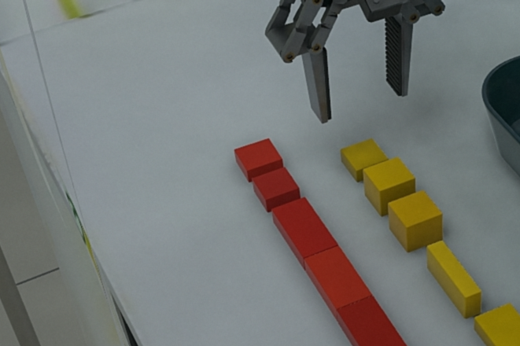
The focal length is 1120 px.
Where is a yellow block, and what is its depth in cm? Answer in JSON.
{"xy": [440, 252], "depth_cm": 76.2}
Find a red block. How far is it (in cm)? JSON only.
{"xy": [301, 237], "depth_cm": 79.2}
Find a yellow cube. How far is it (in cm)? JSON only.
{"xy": [417, 212], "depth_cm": 78.6}
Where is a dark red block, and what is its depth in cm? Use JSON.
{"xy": [374, 328], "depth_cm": 72.8}
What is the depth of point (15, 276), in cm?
185.1
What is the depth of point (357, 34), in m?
0.994
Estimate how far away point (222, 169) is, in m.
0.871
